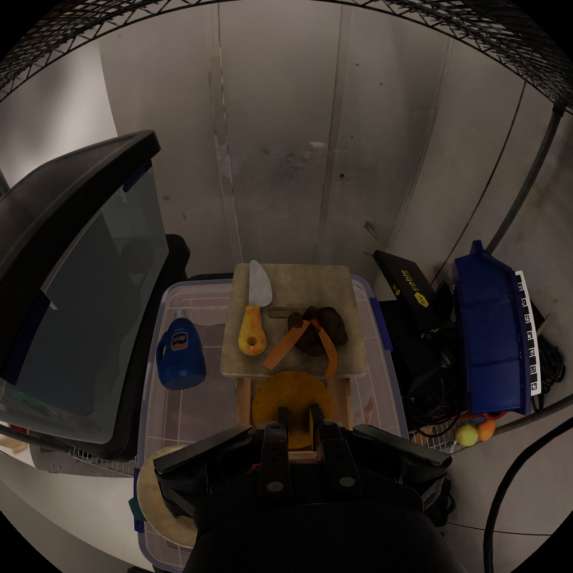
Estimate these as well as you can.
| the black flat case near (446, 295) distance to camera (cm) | 53.2 |
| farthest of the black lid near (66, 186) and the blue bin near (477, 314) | blue bin |
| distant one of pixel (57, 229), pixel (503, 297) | pixel (503, 297) |
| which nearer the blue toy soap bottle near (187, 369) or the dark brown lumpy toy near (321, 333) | dark brown lumpy toy |
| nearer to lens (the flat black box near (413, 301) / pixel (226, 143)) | flat black box near (413, 301) |
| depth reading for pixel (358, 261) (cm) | 149.0 |
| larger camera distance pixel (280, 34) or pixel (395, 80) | pixel (395, 80) |
